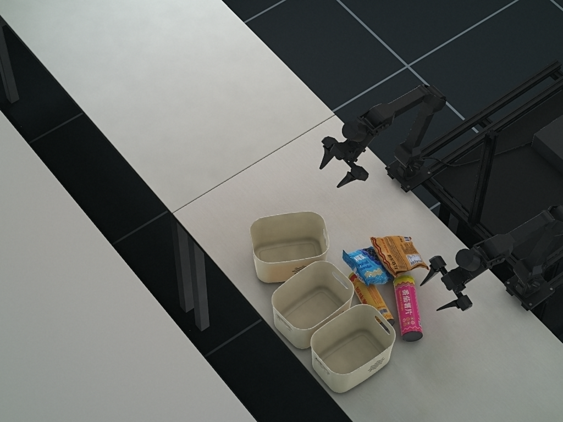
**Question:** Is it point (513, 104) or the cream bin @ (367, 337) that's farther from the camera?
(A) point (513, 104) (B) the cream bin @ (367, 337)
**Answer:** A

**Question:** what depth is the pink chip can @ (405, 285) at
(A) 15.4 m (B) 4.5 m (C) 6.8 m (D) 10.2 m
**Answer:** B

**Question:** Point (526, 398) — depth?
(A) 7.3 m (B) 4.4 m
**Answer:** B

**Question:** the depth at point (369, 396)?
(A) 4.4 m (B) 2.2 m
**Answer:** A

**Question:** Estimate how far from the lens the orange food bag @ (397, 255) is.
(A) 4.5 m (B) 2.2 m
**Answer:** A

**Question:** What's the z-distance of point (494, 128) from the camera?
(A) 4.9 m (B) 0.6 m (C) 2.5 m (D) 1.2 m
**Answer:** A

**Question:** What's the z-distance of point (227, 265) from the camera?
(A) 4.6 m (B) 9.4 m (C) 6.6 m
**Answer:** A

**Question:** Say the depth of point (555, 241).
(A) 2.0 m (B) 4.3 m (C) 0.9 m
**Answer:** B

